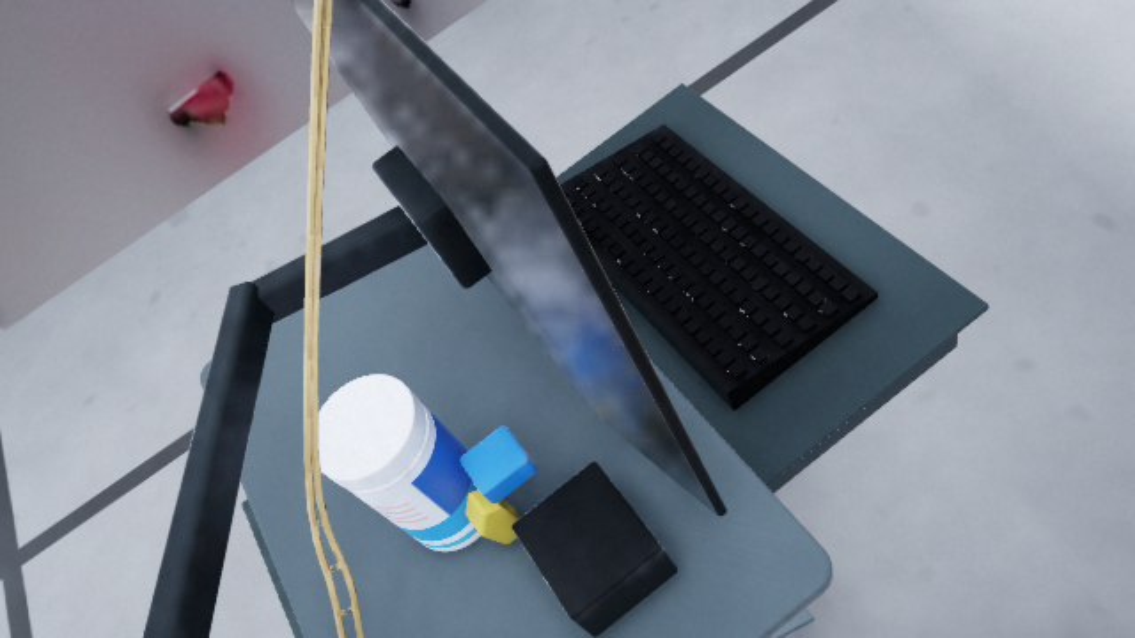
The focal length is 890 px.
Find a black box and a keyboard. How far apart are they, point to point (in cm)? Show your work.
Black box: pixel (609, 575), depth ≈ 76.6 cm
Keyboard: pixel (648, 236), depth ≈ 114.5 cm
Gap in the image plane ≈ 33.4 cm
Depth gap = 114.5 - 76.6 = 37.9 cm
Distance = √(gap in the image plane² + depth gap²) = √(33.4² + 37.9²) = 50.5 cm
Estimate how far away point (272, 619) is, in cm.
199.0
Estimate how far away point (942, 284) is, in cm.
101.0
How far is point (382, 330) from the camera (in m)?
1.106
